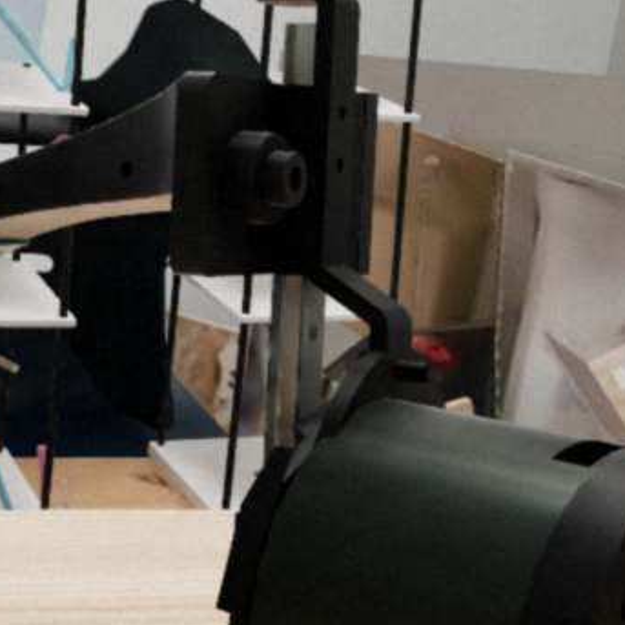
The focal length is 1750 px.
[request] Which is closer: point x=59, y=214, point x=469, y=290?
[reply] point x=59, y=214
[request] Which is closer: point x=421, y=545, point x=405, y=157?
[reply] point x=421, y=545
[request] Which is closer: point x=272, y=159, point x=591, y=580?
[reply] point x=591, y=580
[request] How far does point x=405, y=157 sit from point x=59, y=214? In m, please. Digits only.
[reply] 1.058
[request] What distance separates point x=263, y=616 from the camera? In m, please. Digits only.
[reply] 0.239
